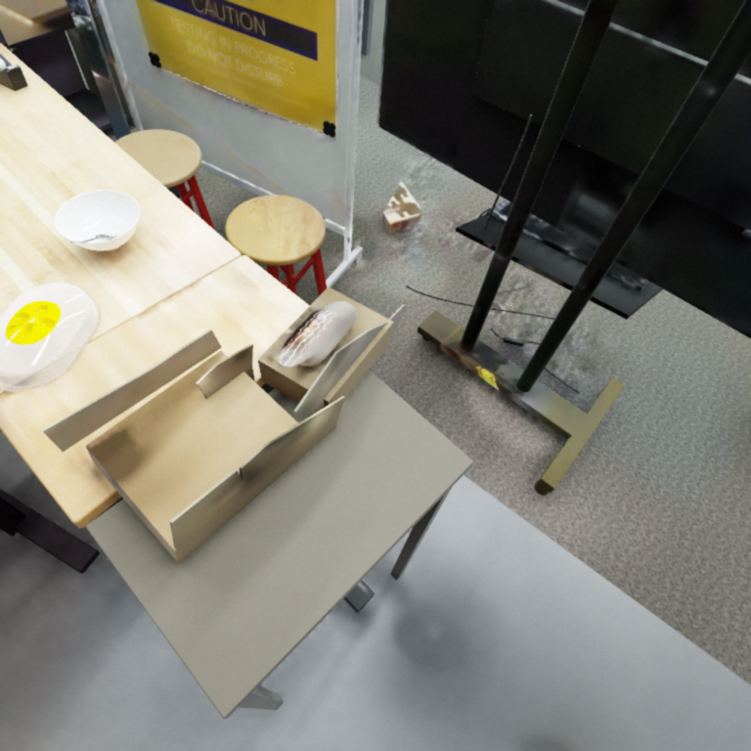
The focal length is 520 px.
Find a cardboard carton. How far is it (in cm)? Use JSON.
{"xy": [221, 407], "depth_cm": 89.8}
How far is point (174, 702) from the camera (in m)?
1.484
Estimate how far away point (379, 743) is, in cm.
147.2
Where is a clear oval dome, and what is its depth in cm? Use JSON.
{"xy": [35, 336], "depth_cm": 96.2}
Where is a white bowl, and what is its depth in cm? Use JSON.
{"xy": [114, 205], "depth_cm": 117.7}
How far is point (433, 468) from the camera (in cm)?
94.2
